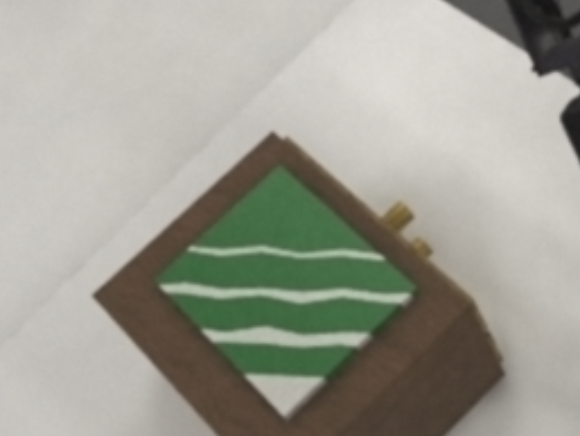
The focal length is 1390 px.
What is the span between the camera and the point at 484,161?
1.108m

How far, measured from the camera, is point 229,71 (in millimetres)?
1295

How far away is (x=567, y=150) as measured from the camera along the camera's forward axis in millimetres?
1088

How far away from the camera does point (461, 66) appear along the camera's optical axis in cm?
116.0

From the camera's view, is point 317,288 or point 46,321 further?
point 46,321

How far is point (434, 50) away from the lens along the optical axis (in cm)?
117.6

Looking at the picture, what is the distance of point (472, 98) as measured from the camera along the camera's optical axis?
1141 millimetres

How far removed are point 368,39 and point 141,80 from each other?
240mm

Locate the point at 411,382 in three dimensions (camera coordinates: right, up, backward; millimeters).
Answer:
(81, -109, -926)

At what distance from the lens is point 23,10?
55.80 inches

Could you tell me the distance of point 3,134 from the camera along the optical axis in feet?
4.411

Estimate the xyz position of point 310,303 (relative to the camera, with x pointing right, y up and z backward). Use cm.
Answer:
(1.4, -5.8, -94.6)

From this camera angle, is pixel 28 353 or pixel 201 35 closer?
pixel 28 353

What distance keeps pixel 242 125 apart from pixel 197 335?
0.282 metres

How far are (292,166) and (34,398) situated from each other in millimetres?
297

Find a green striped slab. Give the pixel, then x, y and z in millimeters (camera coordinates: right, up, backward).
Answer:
(319, 301), at (20, -56, -945)

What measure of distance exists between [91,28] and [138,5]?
0.167 ft

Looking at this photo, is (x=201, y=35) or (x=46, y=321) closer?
(x=46, y=321)
